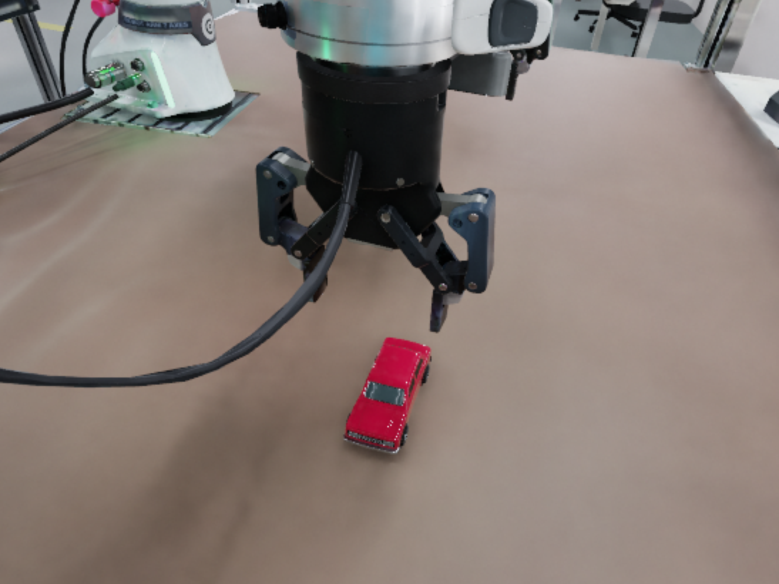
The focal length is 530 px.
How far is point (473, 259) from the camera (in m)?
0.313
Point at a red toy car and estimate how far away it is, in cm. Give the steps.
Location: (388, 413)
Edges: (364, 386), (414, 403)
Size in the image = sqrt((414 - 364)**2 + (403 - 386)**2) = 53 px
Real size ~ 4.2 cm
Depth = focal length * real size / size in the image = 530 * 4.2 / 53 = 42.0 cm
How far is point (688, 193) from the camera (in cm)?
80.3
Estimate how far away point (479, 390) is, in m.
0.473
